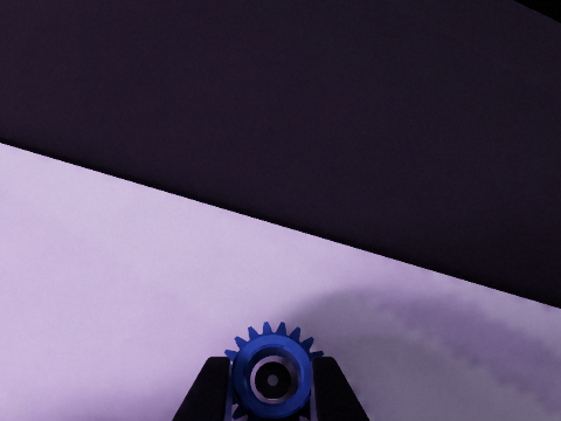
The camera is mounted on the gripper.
point 510,170 distance from viewpoint	18.0cm
distance from camera to point 461,46	19.2cm
camera range to point 188,281	16.4cm
d(point 399,98, point 256,89)	4.1cm
